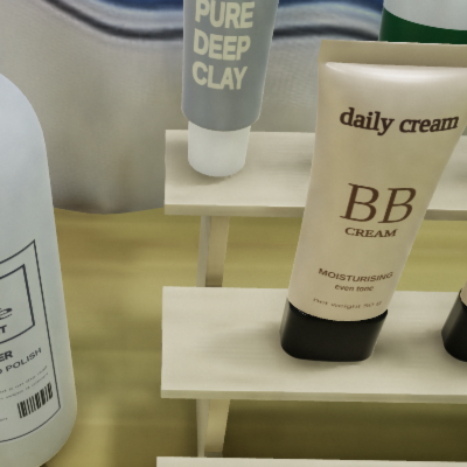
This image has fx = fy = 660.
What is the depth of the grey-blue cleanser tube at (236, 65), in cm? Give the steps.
True size: about 2.9 cm
Edges: (183, 64), (267, 66)
Size in the image = sqrt((267 - 183)^2 + (66 - 64)^2) = 84 px
Depth = focal length * true size / size in the image = 660 * 2.9 / 84 = 22.8 cm
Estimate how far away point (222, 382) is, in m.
0.234
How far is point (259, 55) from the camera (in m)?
0.221
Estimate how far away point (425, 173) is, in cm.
18.2
